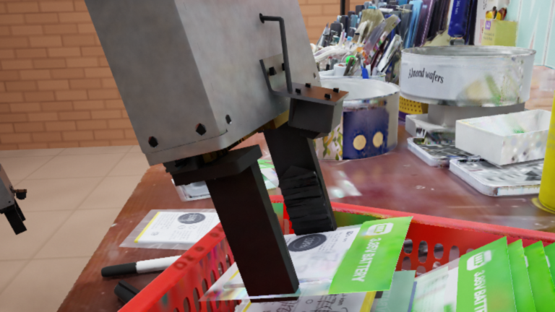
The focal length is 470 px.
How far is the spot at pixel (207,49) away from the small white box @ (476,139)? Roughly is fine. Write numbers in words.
fifty-two centimetres
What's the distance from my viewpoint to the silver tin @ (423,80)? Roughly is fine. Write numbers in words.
seventy centimetres
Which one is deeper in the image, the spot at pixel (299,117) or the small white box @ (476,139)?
the small white box @ (476,139)
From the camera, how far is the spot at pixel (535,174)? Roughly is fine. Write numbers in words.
fifty-eight centimetres
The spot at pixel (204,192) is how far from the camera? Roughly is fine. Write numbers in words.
fifty-five centimetres
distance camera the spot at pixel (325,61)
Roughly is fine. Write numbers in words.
one hundred one centimetres
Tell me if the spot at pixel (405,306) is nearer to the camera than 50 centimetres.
yes
